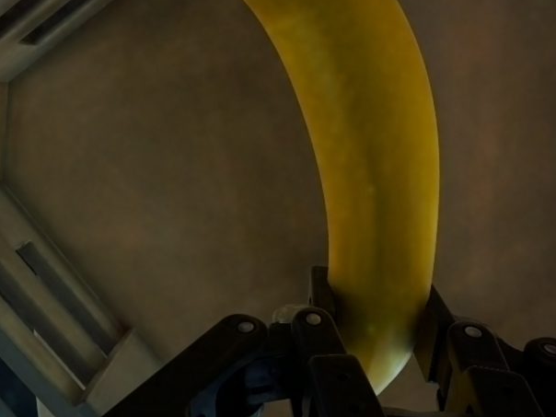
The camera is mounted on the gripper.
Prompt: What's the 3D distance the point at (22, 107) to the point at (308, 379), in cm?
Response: 15.9

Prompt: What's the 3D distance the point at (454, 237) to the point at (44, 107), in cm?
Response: 17.8

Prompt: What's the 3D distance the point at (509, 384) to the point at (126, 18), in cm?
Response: 17.1

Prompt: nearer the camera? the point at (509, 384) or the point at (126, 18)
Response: point at (509, 384)

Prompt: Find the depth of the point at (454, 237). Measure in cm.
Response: 18.6

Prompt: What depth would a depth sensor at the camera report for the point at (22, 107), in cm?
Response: 18.0

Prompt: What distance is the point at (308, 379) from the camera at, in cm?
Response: 10.0

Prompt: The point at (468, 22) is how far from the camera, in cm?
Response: 16.3

